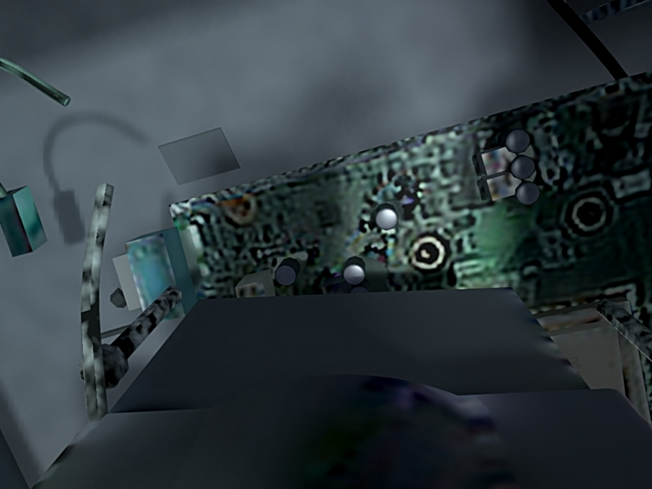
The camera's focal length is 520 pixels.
Operator: Find the distance between the thin black cable near 565,11 and the camera.
A: 9.2 cm B: 13.7 cm C: 30.2 cm D: 20.3 cm
Robot: B
Operator: What's the range from the camera to the spot at pixel 400,93?
A: 66.7 cm B: 31.7 cm C: 15.1 cm D: 7.2 cm
Robot: C
Operator: I'd like the distance from the camera to the spot at pixel 249,364.
A: 5.9 cm B: 9.2 cm
Robot: B
Operator: In the actual world, the thin black cable near 565,11 is how far from the spot at pixel 600,397?
A: 11.1 cm B: 2.8 cm C: 1.4 cm D: 5.5 cm
Robot: A
Operator: For this image, determine the depth of the spot at pixel 48,367.
A: 17.8 cm B: 31.2 cm C: 10.1 cm
Robot: A
Operator: From the camera, how far is the spot at pixel 600,397?
A: 1.8 cm B: 3.5 cm C: 1.0 cm D: 6.7 cm
Robot: D
Operator: What's the distance between the spot at pixel 48,367 and the spot at pixel 249,364?
A: 12.1 cm B: 7.8 cm
Robot: A
